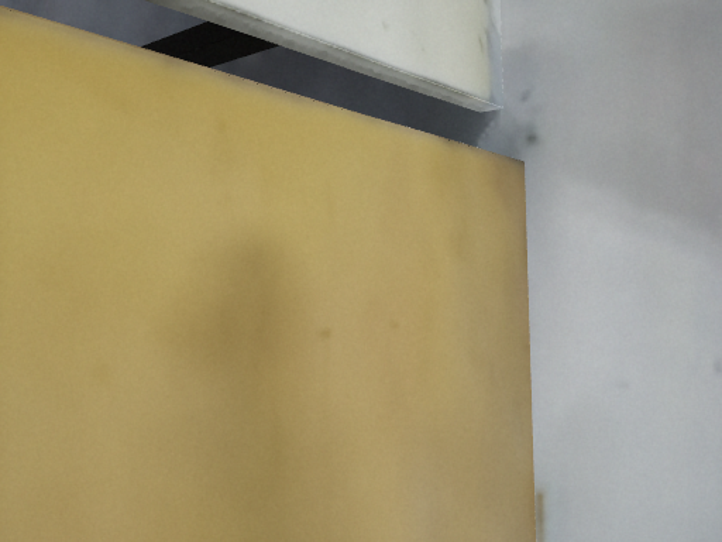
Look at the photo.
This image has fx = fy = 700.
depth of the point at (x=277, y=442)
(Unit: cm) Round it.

26 centimeters or so.

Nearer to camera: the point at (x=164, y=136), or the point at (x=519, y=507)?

The point at (x=164, y=136), I think.

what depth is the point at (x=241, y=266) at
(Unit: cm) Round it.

It's about 25 centimeters away.

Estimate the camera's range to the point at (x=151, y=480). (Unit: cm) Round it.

Roughly 22 centimeters from the viewpoint.

